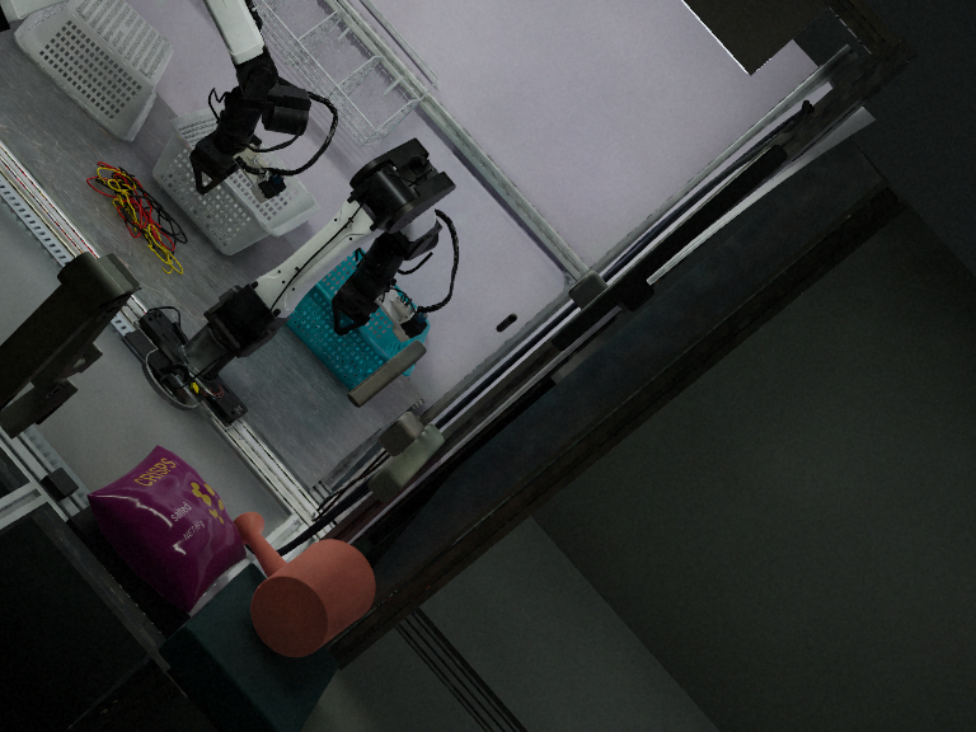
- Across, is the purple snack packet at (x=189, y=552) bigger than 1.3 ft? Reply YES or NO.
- NO.
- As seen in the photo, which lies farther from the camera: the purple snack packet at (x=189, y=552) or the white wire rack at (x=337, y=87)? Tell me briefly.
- The white wire rack, it's more distant.
